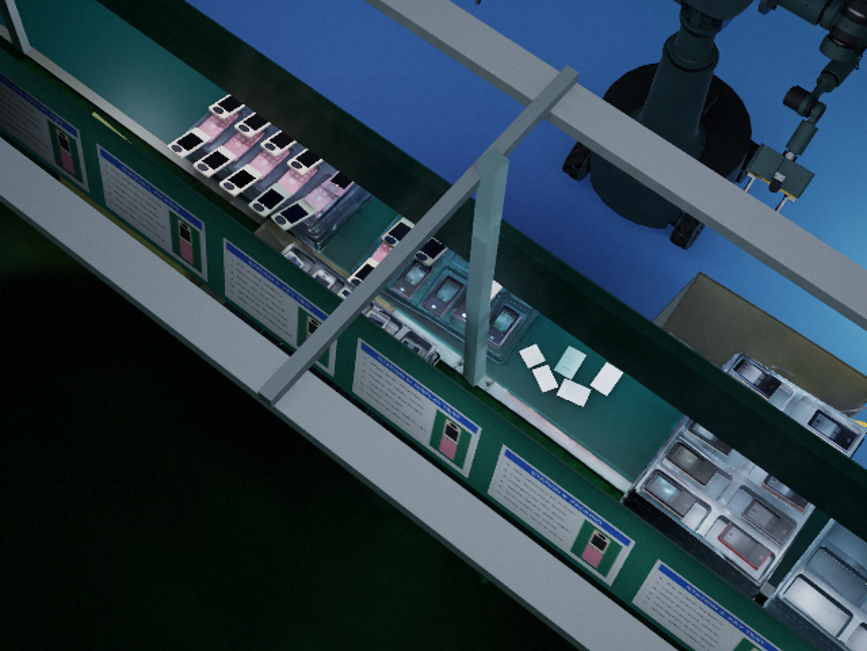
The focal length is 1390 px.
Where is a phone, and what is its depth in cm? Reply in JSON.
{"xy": [679, 498], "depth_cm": 300.5}
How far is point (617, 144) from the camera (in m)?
2.636
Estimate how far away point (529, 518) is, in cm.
268.8
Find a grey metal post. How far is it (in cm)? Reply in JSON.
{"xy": [476, 330], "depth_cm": 304.5}
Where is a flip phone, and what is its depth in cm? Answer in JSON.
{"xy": [274, 200], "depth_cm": 338.3}
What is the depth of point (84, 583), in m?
3.041
